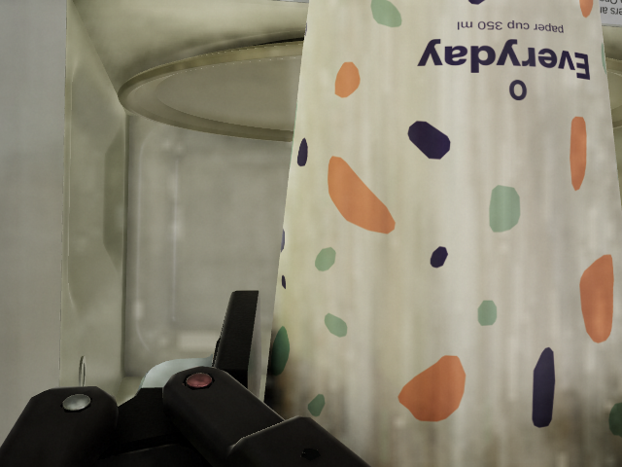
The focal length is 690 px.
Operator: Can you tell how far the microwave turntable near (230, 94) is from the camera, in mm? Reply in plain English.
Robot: From the lens, the microwave turntable near (230, 94) is about 385 millimetres away.
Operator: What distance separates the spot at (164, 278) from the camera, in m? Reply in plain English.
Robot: The z-distance from the camera to the spot at (164, 278) is 0.534 metres.
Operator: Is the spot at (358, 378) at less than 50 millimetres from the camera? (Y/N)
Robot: N.
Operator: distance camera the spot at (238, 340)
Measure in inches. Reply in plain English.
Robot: The spot at (238, 340) appears at a camera distance of 5.1 inches.
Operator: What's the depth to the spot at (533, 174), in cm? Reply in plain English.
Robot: Measured from the camera, the spot at (533, 174) is 11.5 centimetres away.
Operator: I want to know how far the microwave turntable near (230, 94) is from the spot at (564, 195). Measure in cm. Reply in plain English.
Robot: distance from the microwave turntable near (230, 94) to the spot at (564, 195) is roughly 29.0 centimetres
